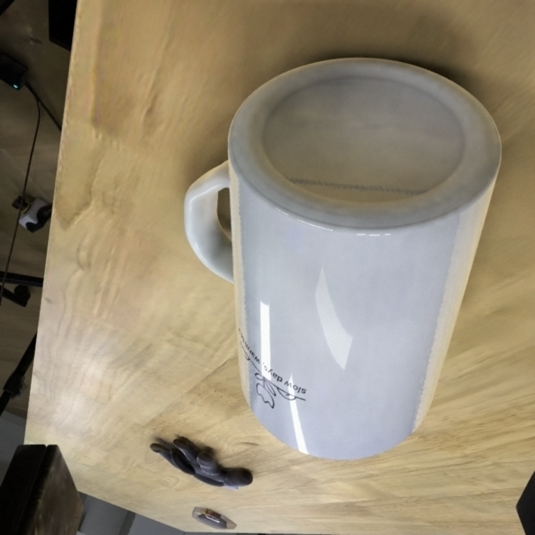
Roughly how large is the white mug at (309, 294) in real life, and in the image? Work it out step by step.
Real span ≈ 13.7 cm
Endpoints: (270, 433), (377, 58)
Apparent span = √((377 − 270)² + (433 − 58)²) = 390 px
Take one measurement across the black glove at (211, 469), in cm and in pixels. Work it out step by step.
Real span ≈ 12.3 cm
Endpoints: (155, 443), (245, 486)
Apparent span = √((245 − 155)² + (486 − 443)²) = 100 px
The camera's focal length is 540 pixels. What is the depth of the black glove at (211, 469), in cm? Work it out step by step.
Distance = focal length × real span ÷ apparent span = 540 × 12.3 ÷ 100 = 66.4 cm
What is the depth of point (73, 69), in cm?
19.8
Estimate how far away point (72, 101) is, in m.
0.213
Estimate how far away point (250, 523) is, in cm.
105.5
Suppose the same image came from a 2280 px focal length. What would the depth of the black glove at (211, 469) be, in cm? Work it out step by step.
Distance = focal length × real span ÷ apparent span = 2280 × 12.3 ÷ 100 = 280.4 cm
